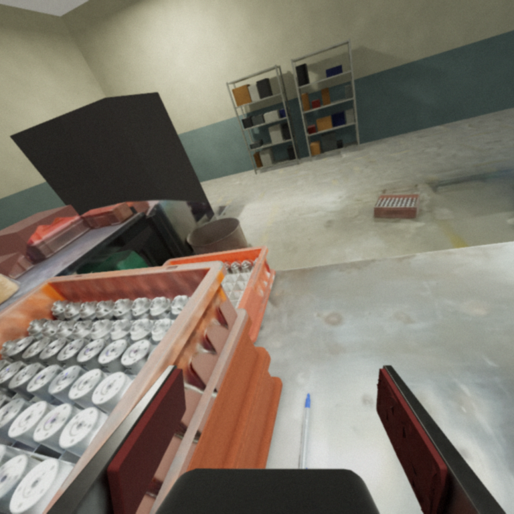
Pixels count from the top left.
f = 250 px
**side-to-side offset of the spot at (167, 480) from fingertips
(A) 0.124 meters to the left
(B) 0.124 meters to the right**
A

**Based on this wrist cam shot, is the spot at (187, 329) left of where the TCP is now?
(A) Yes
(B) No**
A

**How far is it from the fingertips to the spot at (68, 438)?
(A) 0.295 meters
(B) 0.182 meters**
A

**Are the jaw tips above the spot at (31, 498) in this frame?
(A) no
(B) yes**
B

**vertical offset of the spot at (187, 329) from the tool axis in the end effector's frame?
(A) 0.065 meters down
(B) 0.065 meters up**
A

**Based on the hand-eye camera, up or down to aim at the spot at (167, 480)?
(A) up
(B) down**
B

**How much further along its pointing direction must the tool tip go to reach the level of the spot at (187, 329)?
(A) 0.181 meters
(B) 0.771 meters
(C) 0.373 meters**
A

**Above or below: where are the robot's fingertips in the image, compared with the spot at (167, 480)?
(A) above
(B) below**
A

